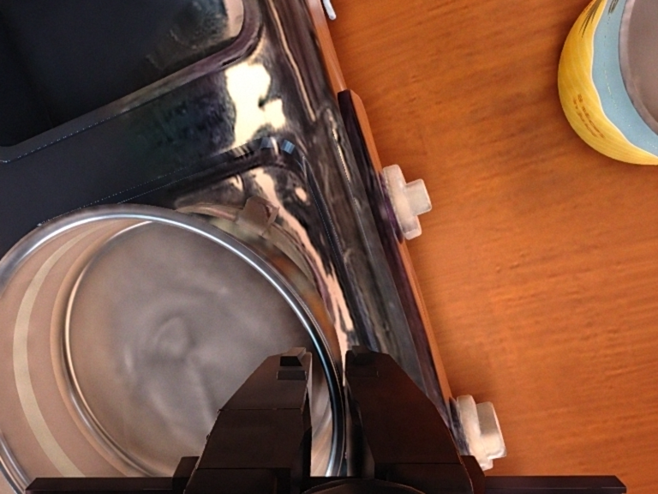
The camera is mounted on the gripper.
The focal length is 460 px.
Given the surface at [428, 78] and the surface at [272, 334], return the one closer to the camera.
That would be the surface at [272, 334].
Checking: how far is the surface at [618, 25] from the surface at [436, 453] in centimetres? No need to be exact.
I get 11 centimetres.
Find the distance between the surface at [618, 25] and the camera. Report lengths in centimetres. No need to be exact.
11 centimetres from the camera.
